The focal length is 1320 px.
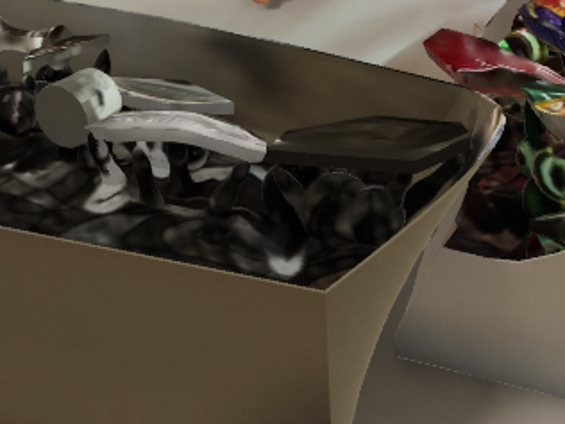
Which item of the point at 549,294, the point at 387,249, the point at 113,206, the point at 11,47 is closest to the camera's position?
the point at 387,249

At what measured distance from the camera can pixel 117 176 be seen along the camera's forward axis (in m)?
0.65

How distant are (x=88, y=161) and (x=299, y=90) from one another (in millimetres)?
115

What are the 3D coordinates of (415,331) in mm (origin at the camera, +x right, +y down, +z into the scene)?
(63, 57, 621)

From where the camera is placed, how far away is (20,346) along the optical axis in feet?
1.84

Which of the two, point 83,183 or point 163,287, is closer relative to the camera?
point 163,287

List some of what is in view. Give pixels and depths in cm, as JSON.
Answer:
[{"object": "short grey cylinder", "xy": [70, 115], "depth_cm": 64.6}, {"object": "dark plate", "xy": [408, 138], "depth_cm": 59.9}]

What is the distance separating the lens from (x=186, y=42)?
71.0 centimetres

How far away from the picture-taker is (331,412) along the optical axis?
0.51 metres

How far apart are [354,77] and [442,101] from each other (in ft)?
0.16

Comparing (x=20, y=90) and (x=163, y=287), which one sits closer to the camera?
(x=163, y=287)

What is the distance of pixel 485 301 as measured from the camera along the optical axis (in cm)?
59.3

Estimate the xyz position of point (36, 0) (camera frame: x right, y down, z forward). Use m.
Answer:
(-0.133, -0.114, 0.739)

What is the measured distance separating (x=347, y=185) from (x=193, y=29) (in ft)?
0.49

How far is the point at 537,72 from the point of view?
2.084 feet

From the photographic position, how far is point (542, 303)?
57.9 centimetres

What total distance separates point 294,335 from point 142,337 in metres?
0.07

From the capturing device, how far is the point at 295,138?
61.4 cm
